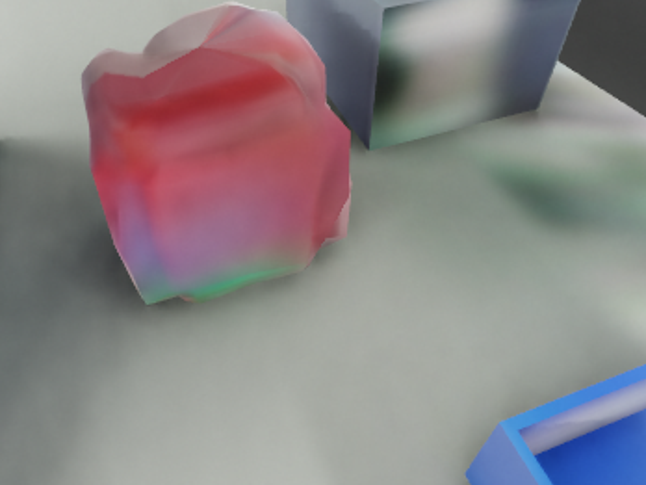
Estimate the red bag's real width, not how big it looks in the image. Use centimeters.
7.8 cm

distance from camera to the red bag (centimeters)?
15.5 cm

